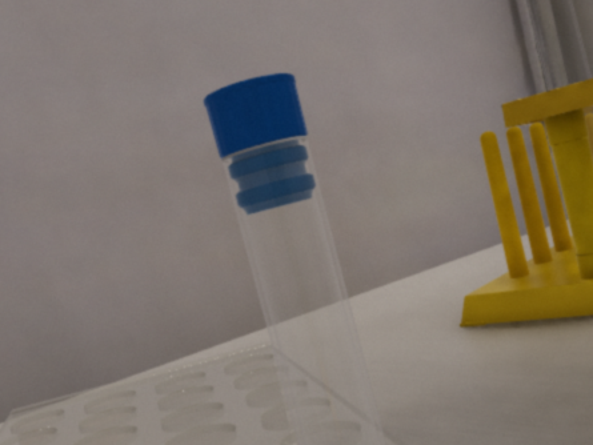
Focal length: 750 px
From the lens, the blue capped test tube at pixel <333, 380> is about 9.7 cm away.
Depth-wise, of the yellow test tube rack at pixel <571, 292> and point <23, 69>, the nearer is the yellow test tube rack at pixel <571, 292>.
Out of the clear tube at pixel <560, 68> and point <523, 223>, the one further from the camera is point <523, 223>.
The estimated depth of point <321, 19> from the camera is 59.5 cm.
Of point <471, 264> and point <448, 440>, the more distant from the viewpoint is point <471, 264>.
The camera is separated from point <417, 71> by 65.9 cm.
The depth of point <137, 343> is 46.1 cm.
